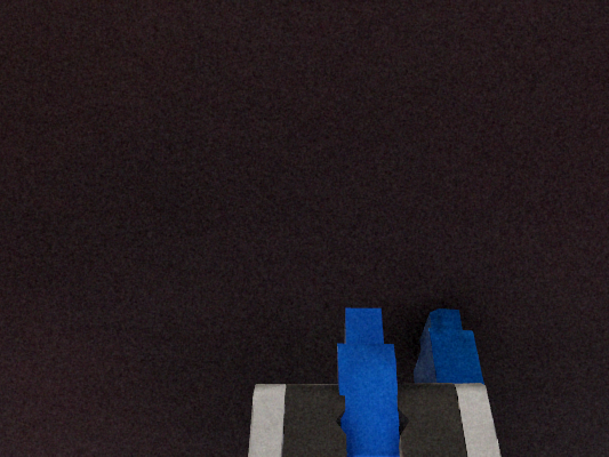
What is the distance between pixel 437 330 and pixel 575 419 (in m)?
0.084

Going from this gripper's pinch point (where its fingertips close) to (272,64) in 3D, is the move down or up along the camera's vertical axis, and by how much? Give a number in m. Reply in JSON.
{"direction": "up", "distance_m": 0.061}

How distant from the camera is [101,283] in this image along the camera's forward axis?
0.181 metres

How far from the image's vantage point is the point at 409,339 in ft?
0.651

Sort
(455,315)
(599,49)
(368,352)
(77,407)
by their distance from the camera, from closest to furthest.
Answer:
(368,352), (599,49), (455,315), (77,407)

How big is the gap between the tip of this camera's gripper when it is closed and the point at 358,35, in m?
0.067

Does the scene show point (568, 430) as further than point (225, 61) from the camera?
Yes

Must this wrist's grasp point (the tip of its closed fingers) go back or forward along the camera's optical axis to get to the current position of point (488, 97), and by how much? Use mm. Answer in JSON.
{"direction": "forward", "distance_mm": 23}

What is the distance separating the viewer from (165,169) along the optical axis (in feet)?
0.505

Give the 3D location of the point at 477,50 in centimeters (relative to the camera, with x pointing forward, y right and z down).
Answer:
(13.3, 3.4, -3.5)

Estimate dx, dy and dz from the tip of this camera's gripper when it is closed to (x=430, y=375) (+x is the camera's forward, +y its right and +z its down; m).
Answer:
(0.058, 0.022, 0.009)

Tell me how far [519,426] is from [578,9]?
15.3 cm

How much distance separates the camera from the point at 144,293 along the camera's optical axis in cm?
18.3

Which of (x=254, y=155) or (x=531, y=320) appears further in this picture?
(x=531, y=320)

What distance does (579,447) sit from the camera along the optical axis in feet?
0.799

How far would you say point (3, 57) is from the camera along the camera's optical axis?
134 mm

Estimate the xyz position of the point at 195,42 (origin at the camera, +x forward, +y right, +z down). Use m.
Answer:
(0.132, -0.021, -0.035)

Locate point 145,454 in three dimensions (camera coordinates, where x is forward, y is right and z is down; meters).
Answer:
(0.245, -0.056, 0.080)

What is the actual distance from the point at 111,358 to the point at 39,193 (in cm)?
6.5

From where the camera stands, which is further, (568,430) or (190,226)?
(568,430)

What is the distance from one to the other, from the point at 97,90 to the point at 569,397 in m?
0.172

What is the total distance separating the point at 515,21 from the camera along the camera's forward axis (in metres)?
0.129

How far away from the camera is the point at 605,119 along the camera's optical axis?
0.144 metres

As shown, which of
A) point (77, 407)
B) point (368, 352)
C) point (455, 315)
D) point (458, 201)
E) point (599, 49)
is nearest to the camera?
point (368, 352)

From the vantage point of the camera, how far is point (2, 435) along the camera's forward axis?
0.235 meters

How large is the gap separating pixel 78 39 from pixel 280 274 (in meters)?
0.076

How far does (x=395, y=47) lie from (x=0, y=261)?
0.112 metres
